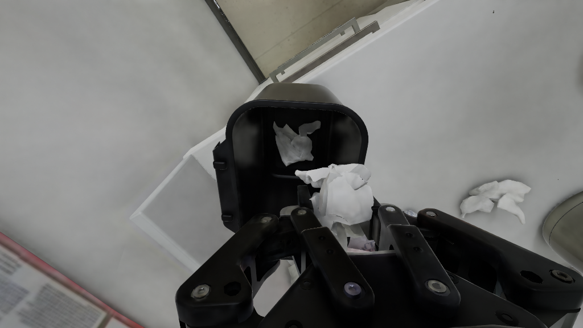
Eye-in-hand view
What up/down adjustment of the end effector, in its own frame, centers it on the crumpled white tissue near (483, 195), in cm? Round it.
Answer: Down: 10 cm.
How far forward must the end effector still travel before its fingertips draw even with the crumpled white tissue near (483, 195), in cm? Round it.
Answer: 21 cm.
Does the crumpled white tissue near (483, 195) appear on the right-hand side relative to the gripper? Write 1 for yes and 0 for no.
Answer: 1
